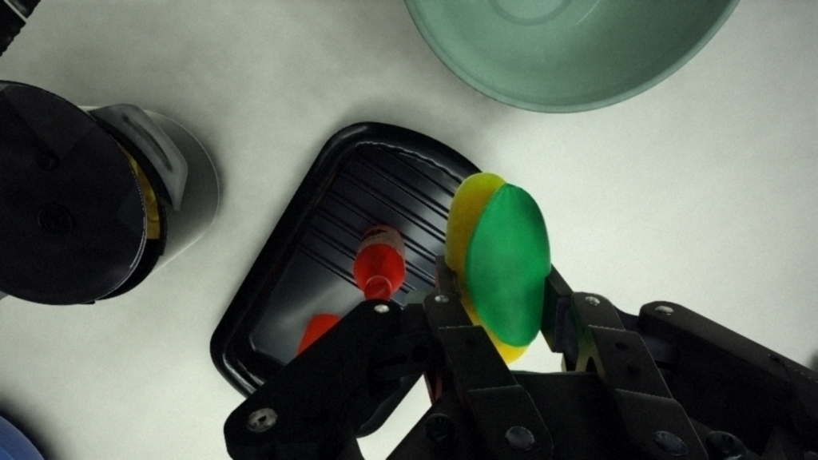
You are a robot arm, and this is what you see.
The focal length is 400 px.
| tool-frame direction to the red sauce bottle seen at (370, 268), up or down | down |
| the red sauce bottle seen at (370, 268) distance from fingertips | 0.086 metres |
